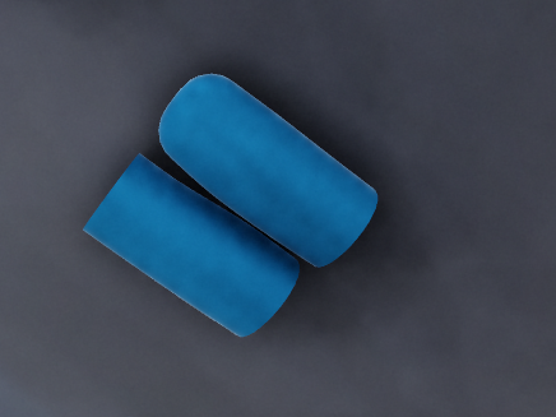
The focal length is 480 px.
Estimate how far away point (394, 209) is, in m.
0.15
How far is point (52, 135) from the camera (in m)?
0.14
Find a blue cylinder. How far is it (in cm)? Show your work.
Position in the image: (218, 153)
Endpoints: (172, 100), (357, 238)
Apparent size = sqrt((357 - 172)^2 + (238 - 100)^2) = 231 px
Real size ≈ 6.0 cm
Distance from the camera = focal length * real size / apparent size = 480 * 6.0 / 231 = 12.5 cm
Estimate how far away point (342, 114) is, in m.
0.14
